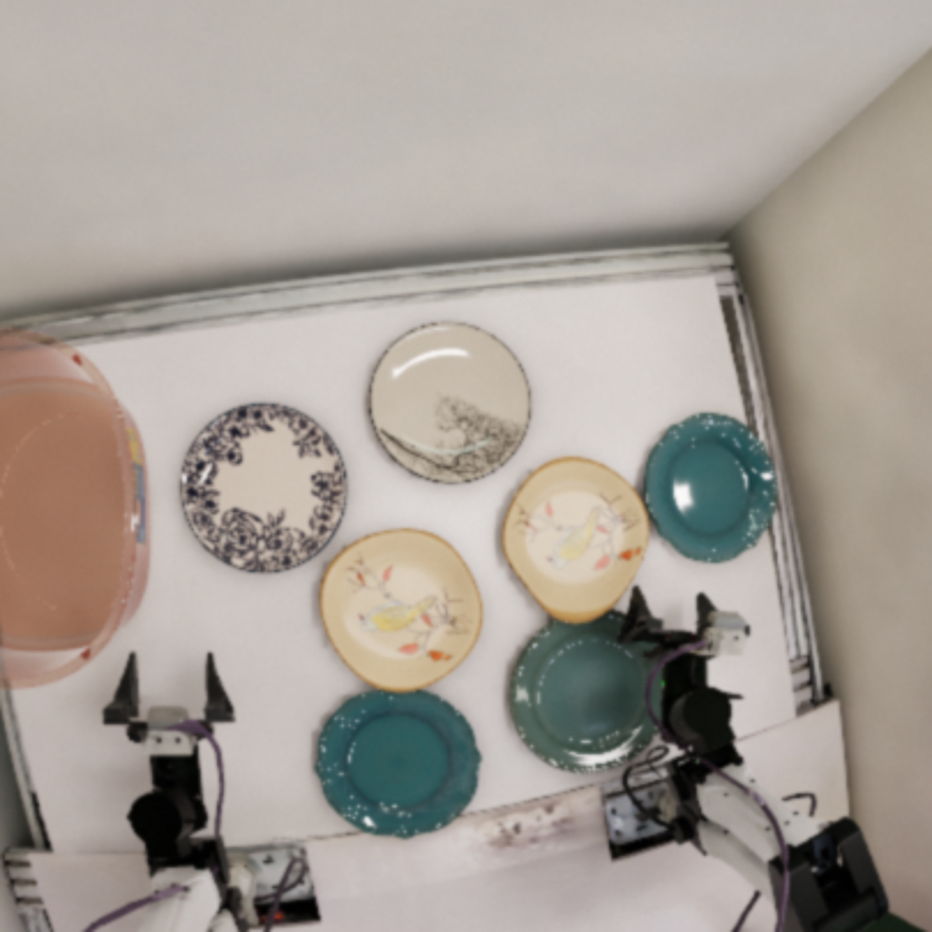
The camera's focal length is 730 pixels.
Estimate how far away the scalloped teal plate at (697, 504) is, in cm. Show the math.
Real size ≈ 21.2 cm
Edges: (710, 413), (710, 562)
Size in pixels = 562 - 413 = 149 px
Depth = focal length × real size / size in pixels = 730 × 21.2 / 149 = 103.9 cm
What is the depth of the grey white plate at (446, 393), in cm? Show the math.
Real size ≈ 21.5 cm
Edges: (449, 322), (449, 483)
Size in pixels = 483 - 322 = 161 px
Depth = focal length × real size / size in pixels = 730 × 21.5 / 161 = 97.5 cm
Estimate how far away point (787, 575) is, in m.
1.059
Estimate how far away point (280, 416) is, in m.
0.910
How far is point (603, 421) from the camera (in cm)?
101.8
